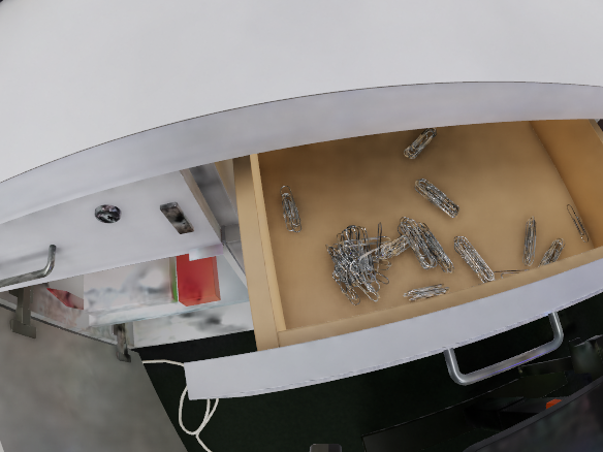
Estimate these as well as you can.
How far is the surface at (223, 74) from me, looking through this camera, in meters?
0.175 m.

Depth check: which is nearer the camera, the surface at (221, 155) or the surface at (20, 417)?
The surface at (221, 155).

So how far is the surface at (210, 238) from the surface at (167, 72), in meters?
0.184 m.

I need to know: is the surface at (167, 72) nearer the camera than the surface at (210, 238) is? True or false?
True.

